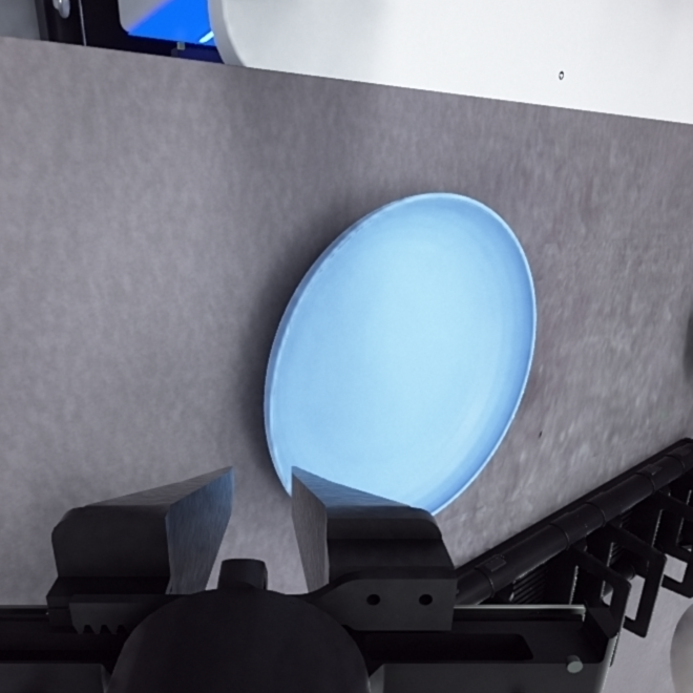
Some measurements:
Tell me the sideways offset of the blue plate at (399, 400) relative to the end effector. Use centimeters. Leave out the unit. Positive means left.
-8.0
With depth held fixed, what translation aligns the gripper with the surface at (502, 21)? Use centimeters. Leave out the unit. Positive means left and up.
(-12.9, 19.3)
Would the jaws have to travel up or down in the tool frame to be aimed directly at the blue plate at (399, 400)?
down
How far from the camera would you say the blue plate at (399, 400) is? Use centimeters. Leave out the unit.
34.5
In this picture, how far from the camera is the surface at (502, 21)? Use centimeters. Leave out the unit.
30.4
